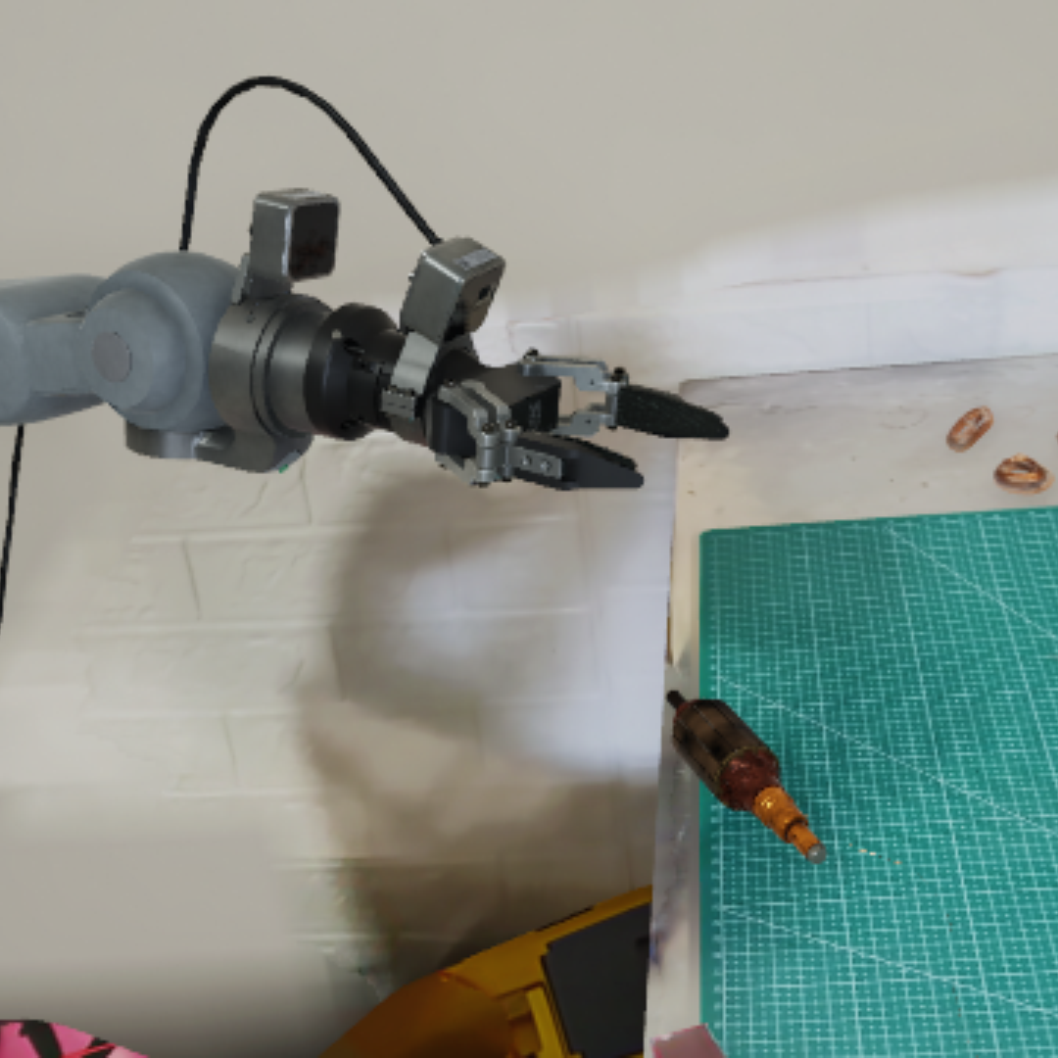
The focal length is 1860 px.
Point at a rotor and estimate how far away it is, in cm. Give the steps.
Pixel: (721, 747)
Opposite edges: (720, 801), (772, 749)
Size in pixels = sqrt((772 - 720)^2 + (801 - 749)^2) = 74 px
Real size ≈ 3.2 cm
Depth = focal length * real size / size in pixels = 1860 * 3.2 / 74 = 80.4 cm
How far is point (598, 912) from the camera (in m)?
1.42
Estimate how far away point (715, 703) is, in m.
0.85
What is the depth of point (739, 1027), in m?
0.70
